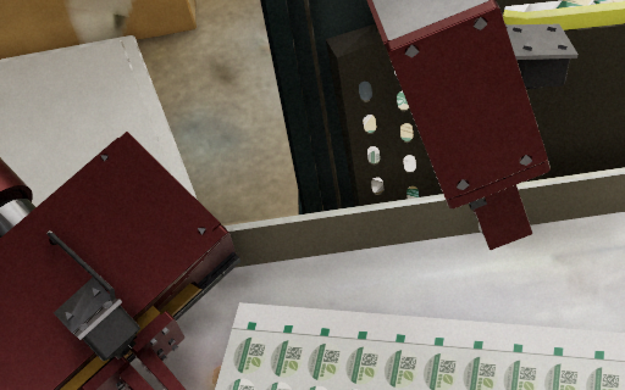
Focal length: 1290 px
the point at (508, 224) or the point at (285, 182) nearer camera: the point at (508, 224)
the point at (197, 145) z distance from camera: 1.99 meters
camera-to-point at (50, 326) distance: 0.66 meters
distance from camera to the point at (430, 239): 0.74 meters
the point at (237, 219) depth (from camera): 1.88 meters
the point at (210, 141) z-depth: 1.99 meters
